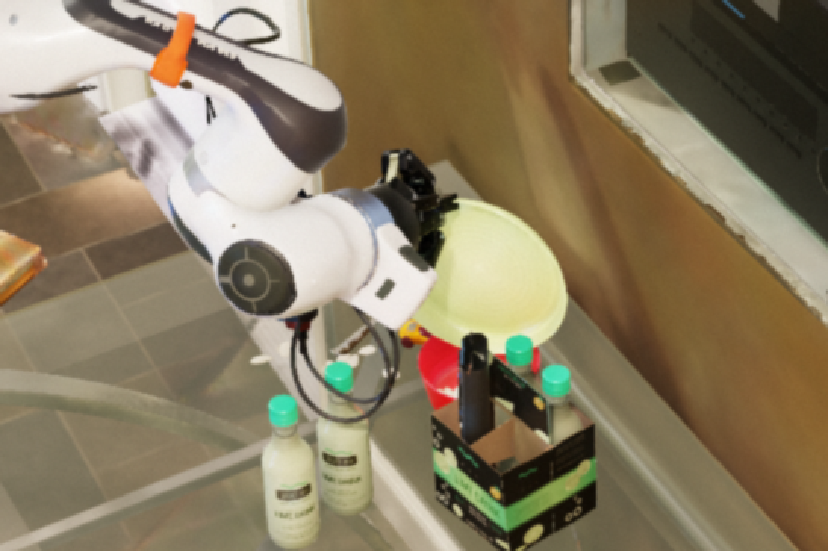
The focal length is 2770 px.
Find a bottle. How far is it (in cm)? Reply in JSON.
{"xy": [356, 480], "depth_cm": 258.2}
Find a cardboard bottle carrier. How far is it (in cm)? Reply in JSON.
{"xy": [477, 500], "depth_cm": 255.7}
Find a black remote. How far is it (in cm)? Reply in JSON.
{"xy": [468, 420], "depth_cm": 252.4}
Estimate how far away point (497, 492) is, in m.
2.516
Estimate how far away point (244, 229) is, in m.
2.306
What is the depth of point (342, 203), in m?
2.388
